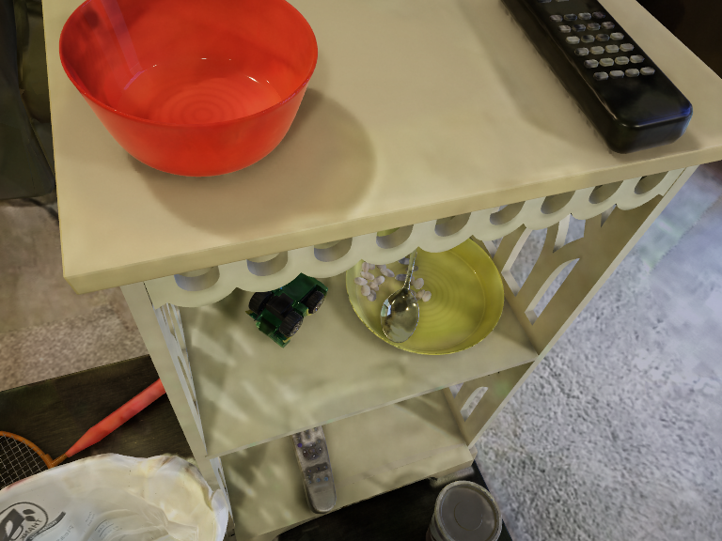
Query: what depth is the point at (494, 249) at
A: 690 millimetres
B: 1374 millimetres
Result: A
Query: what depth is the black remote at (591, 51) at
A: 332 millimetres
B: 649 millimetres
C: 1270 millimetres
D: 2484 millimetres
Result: A
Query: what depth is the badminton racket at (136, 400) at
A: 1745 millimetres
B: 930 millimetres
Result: B
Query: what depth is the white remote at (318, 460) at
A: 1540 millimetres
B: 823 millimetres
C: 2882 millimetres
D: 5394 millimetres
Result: B
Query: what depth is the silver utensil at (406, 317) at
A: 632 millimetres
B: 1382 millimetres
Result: A
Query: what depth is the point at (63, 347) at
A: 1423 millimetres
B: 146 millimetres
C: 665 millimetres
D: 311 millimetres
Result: A
